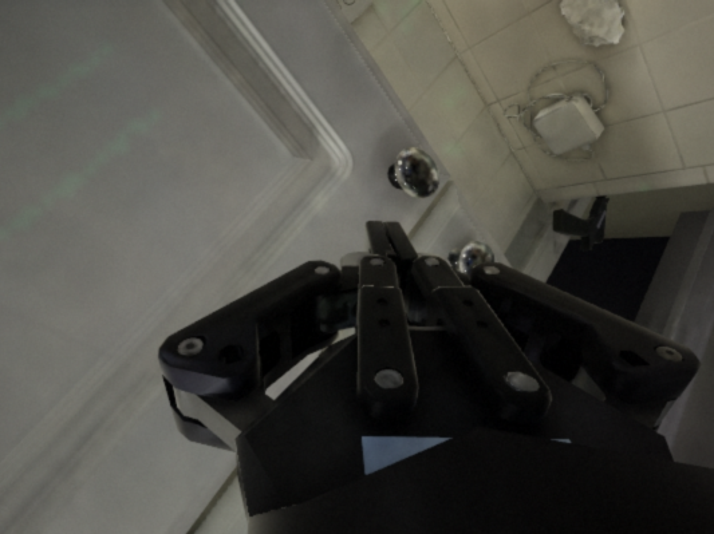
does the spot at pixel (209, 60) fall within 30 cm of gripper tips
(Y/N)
Y
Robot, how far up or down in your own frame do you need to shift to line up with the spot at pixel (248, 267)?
down 2.1 cm
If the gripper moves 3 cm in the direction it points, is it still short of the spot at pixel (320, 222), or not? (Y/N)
Y
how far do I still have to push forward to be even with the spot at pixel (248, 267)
1.8 cm
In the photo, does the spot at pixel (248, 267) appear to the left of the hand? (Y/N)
Y
